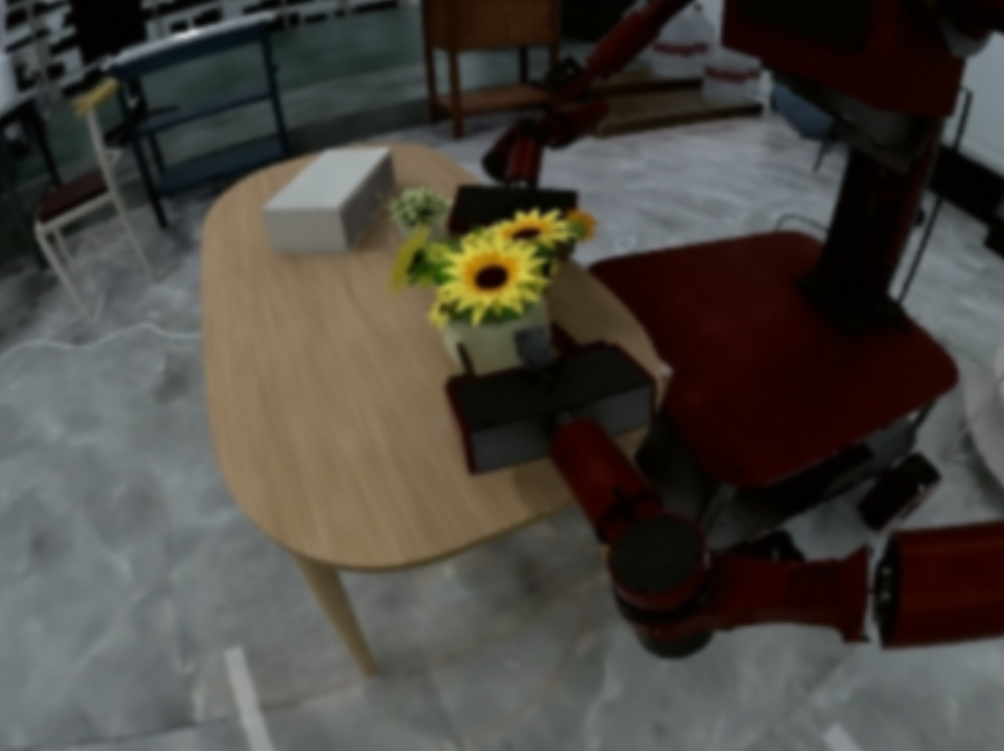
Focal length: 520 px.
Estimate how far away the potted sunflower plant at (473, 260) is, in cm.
54.1
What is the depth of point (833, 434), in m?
0.616
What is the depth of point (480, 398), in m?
0.404
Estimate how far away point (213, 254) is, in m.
0.800
